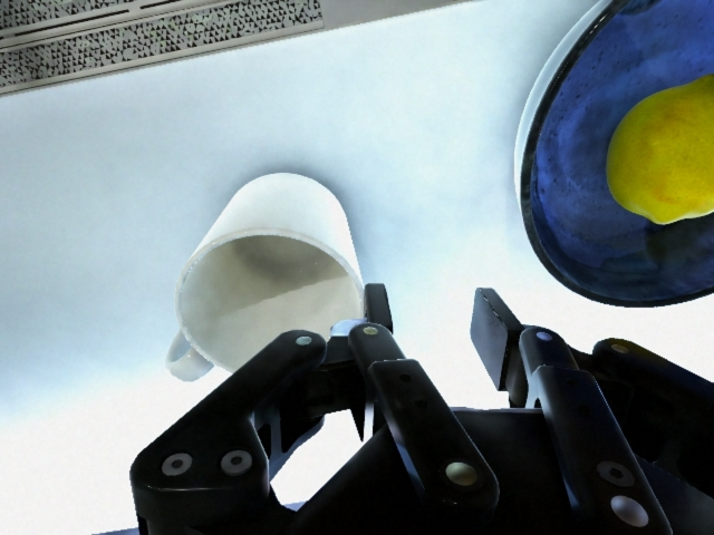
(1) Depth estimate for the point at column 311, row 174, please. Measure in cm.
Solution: approximately 28.6 cm
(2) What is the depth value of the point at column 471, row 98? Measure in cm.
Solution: approximately 26.7 cm
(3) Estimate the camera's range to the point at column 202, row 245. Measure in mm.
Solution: approximately 201 mm
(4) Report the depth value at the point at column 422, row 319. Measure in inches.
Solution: approximately 13.9 in
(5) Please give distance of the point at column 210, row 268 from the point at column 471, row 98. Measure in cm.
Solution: approximately 18.2 cm
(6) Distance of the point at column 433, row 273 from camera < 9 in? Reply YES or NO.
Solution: NO
